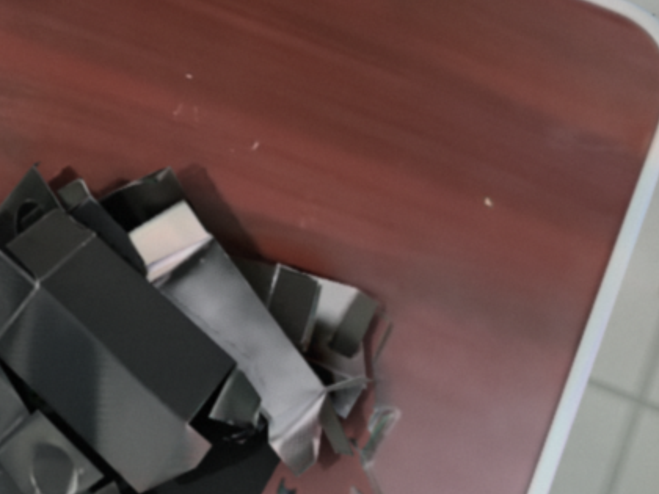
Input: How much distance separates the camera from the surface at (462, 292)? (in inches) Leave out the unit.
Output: 37.4
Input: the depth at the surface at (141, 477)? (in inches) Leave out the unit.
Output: 34.0
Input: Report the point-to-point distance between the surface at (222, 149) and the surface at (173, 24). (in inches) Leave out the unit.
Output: 3.1
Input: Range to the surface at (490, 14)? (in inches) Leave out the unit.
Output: 39.1
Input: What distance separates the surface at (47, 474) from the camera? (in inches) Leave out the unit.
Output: 34.5
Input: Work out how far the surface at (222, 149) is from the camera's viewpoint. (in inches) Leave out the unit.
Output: 37.9
